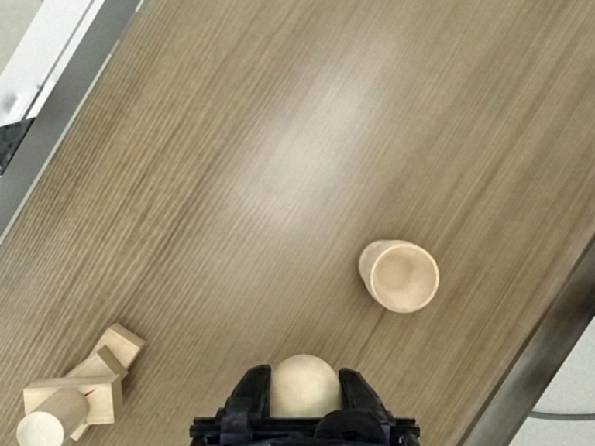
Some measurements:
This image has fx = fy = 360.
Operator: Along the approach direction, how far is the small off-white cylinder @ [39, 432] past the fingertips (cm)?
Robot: 2.1 centimeters
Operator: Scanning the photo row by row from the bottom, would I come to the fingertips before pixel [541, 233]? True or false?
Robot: true
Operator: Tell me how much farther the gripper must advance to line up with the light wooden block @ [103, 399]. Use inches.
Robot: 2.0 inches
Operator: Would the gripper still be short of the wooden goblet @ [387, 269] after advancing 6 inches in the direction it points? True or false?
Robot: false
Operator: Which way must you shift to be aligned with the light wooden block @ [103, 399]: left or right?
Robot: left
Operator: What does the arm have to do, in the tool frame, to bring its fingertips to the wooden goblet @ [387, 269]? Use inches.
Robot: right by 2.5 inches, then up by 2.1 inches, then forward by 2.7 inches
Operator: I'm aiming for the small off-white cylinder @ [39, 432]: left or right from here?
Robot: left
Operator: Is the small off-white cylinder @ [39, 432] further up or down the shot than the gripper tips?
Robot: down
